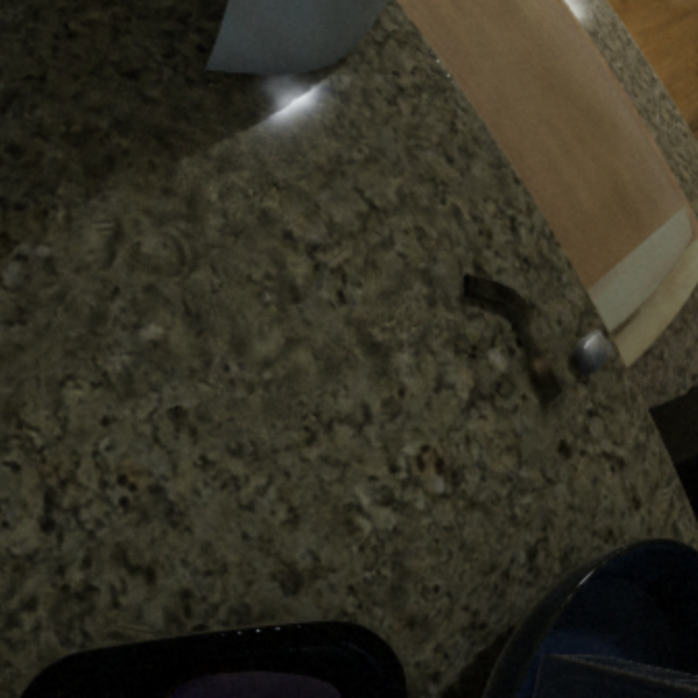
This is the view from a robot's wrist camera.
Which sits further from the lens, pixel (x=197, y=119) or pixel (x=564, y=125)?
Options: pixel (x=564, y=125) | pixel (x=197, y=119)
pixel (x=564, y=125)
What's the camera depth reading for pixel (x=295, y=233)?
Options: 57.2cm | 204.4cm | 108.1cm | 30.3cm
30.3cm
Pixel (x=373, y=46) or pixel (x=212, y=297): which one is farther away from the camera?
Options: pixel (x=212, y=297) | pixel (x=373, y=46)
pixel (x=373, y=46)
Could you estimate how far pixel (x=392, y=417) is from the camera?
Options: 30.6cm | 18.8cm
30.6cm
